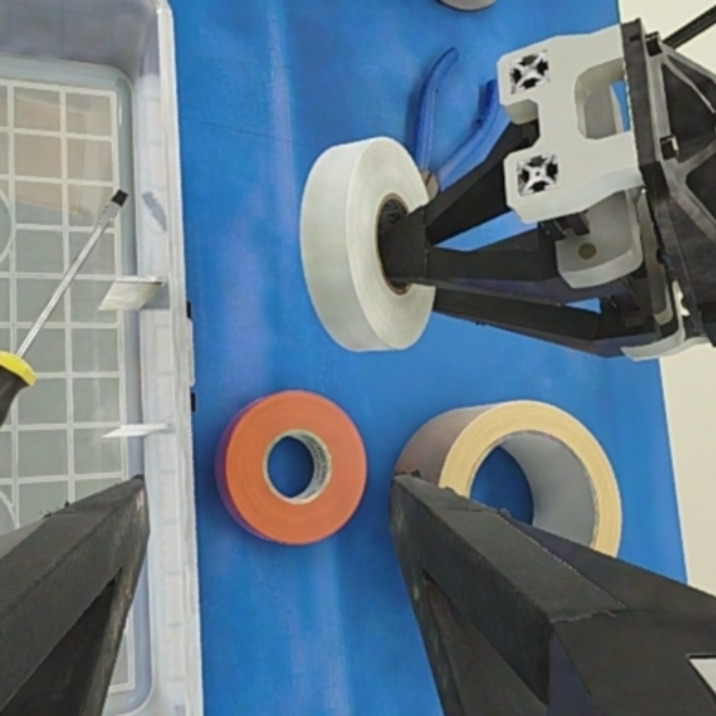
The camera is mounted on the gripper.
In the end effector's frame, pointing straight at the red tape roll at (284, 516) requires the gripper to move down.
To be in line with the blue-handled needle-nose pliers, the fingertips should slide 11.5 centimeters right.
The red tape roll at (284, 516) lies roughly 22.1 centimeters from the fingertips.
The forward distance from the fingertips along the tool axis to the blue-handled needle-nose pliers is 32.9 centimeters.
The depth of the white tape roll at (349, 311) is 25.4 centimeters.
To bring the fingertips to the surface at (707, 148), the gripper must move 10.9 centimeters right, 5.9 centimeters up and 6.1 centimeters forward.
